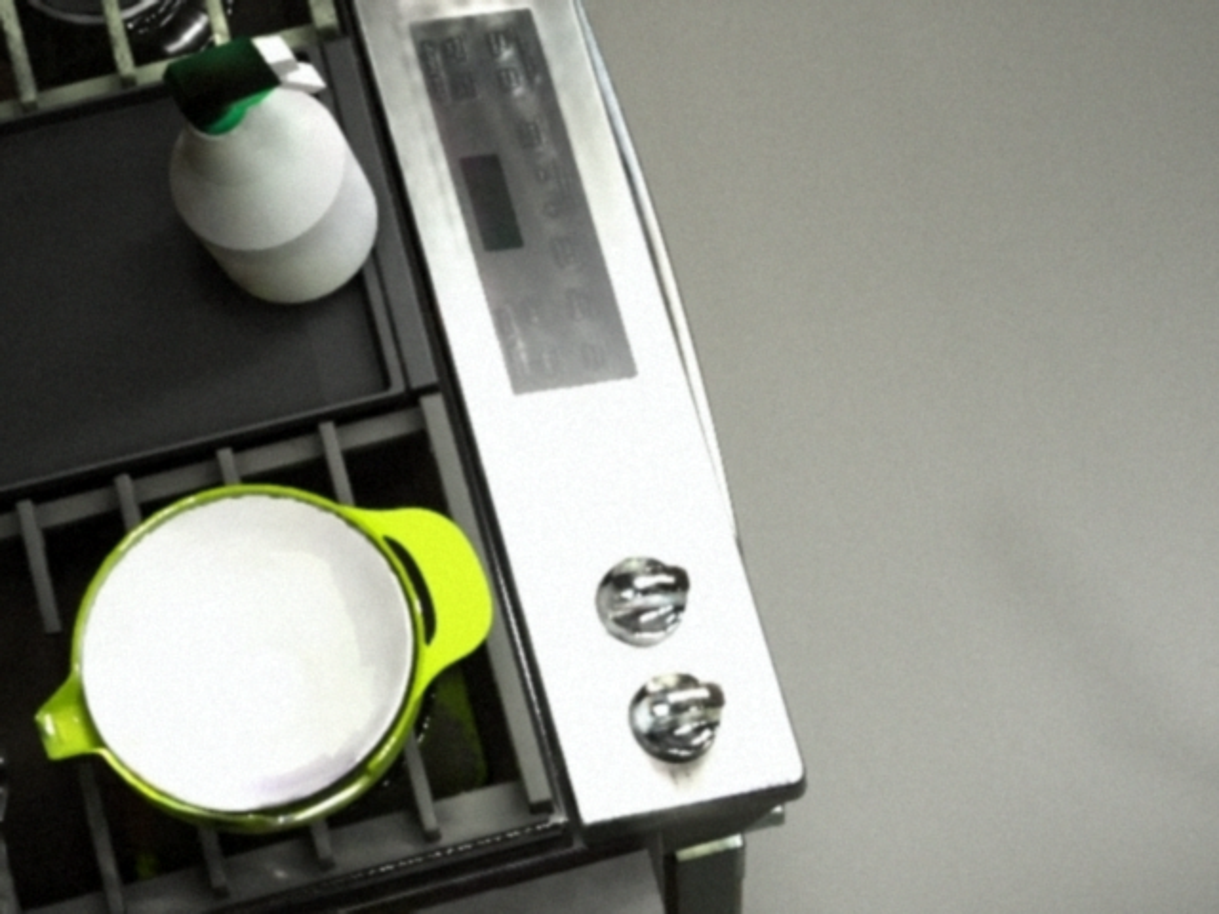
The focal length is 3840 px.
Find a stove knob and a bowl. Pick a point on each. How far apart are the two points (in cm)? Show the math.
Stove knob: at (686, 724), depth ≈ 210.8 cm
Bowl: at (191, 675), depth ≈ 208.3 cm
Difference in the image plane ≈ 27.1 cm
Depth difference = 210.8 - 208.3 = 2.5 cm
Total distance = √(difference in the image plane² + depth difference²) = √(27.1² + 2.5²) = 27.2 cm
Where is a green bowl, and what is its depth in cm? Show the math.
Location: (459, 581)
Edges: (101, 566), (416, 719)
Size in the image = √((416 - 101)² + (719 - 566)²) = 350 px
Actual size ≈ 19.2 cm
Distance from the camera = focal length × actual size / size in the image = 3840 × 19.2 / 350 = 210.7 cm
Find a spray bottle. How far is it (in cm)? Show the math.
Location: (290, 229)
Edges: (177, 210), (342, 135)
Size in the image = √((342 - 177)² + (210 - 135)²) = 181 px
Actual size ≈ 10.0 cm
Distance from the camera = focal length × actual size / size in the image = 3840 × 10.0 / 181 = 212.2 cm
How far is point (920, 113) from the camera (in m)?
3.28
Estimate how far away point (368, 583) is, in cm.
205.5
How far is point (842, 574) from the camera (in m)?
3.14
